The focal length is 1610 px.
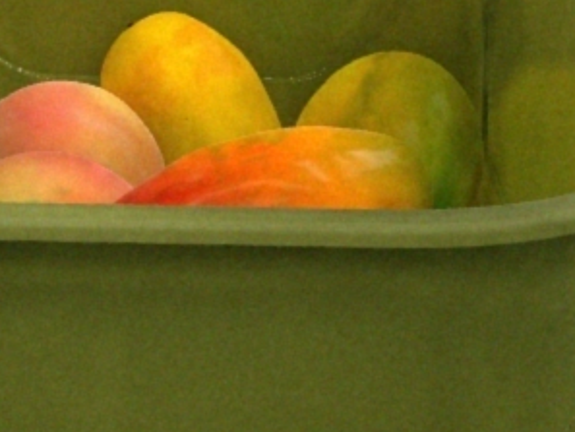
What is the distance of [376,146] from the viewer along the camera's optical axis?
468 mm

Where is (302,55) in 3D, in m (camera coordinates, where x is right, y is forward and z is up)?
(0.006, 0.672, 0.067)

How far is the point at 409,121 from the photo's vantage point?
58.0 centimetres

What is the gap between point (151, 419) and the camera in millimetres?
325

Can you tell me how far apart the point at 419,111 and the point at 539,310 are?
0.871ft

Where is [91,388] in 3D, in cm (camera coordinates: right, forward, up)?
(-3.9, 32.2, -3.5)

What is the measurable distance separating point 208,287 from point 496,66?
0.31 meters

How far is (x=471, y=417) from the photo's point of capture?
1.080 feet

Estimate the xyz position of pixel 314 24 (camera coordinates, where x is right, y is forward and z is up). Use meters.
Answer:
(0.011, 0.667, 0.080)

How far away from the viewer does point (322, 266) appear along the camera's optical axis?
0.31 m

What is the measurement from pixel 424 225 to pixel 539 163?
0.22 metres

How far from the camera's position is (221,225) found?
11.74 inches

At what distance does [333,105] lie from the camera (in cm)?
59.8

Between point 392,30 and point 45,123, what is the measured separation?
16.7 cm

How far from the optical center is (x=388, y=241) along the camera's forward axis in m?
0.30

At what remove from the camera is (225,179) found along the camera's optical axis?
0.45 m

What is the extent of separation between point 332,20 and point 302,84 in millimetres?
30
